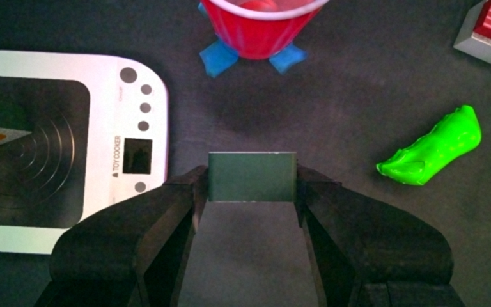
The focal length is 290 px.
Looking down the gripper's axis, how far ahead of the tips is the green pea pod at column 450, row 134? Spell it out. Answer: eight centimetres
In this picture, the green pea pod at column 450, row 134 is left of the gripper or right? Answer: right
